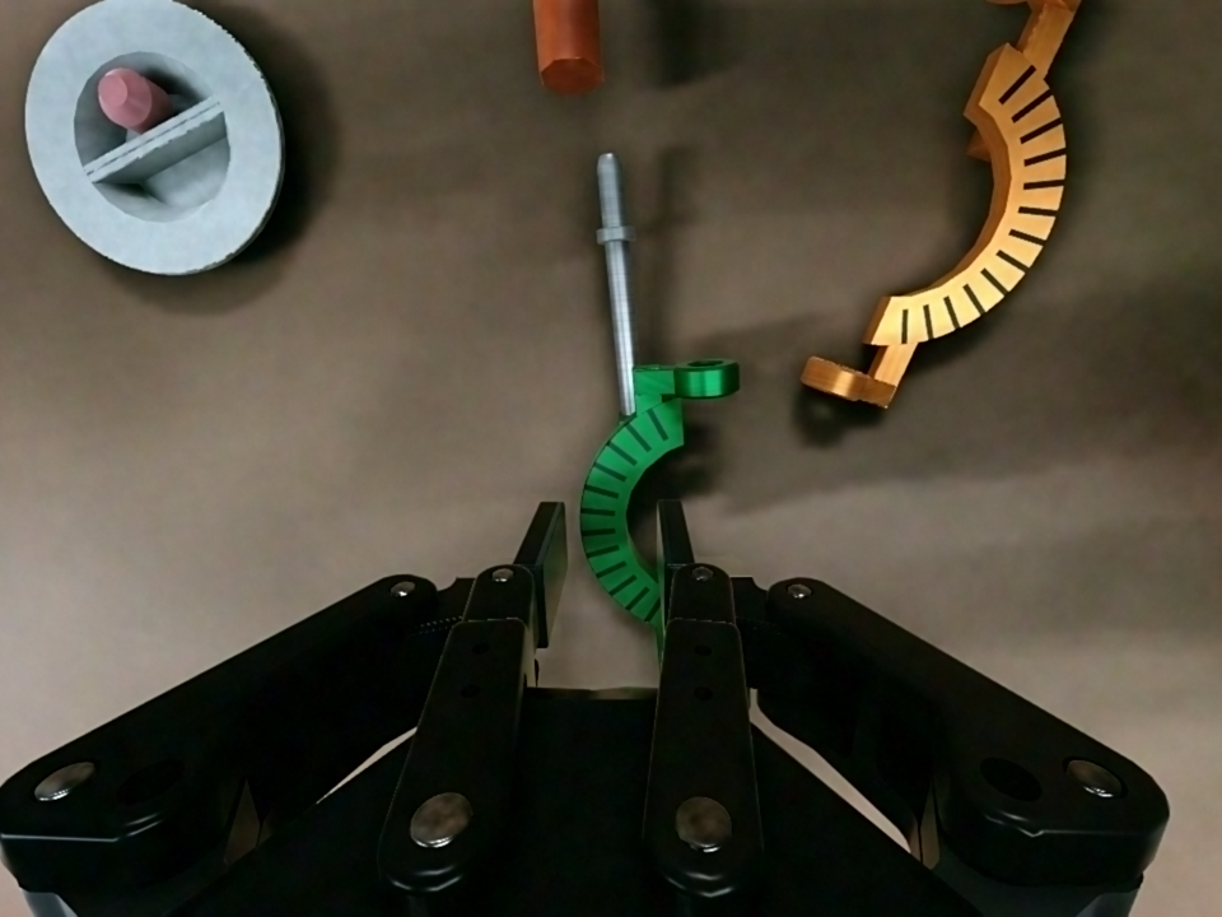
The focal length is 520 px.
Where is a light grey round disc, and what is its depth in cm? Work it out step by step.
Pixel: (234, 140)
Edges: (27, 137), (284, 137)
Span in the image = 284 - 27 = 257 px
True span ~ 7.5 cm
Distance = focal length * true span / span in the image = 520 * 7.5 / 257 = 15.2 cm
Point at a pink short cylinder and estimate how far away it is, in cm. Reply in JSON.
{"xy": [130, 101], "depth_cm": 14.4}
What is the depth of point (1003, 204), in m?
0.144
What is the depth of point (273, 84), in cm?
15.8
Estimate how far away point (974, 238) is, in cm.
16.1
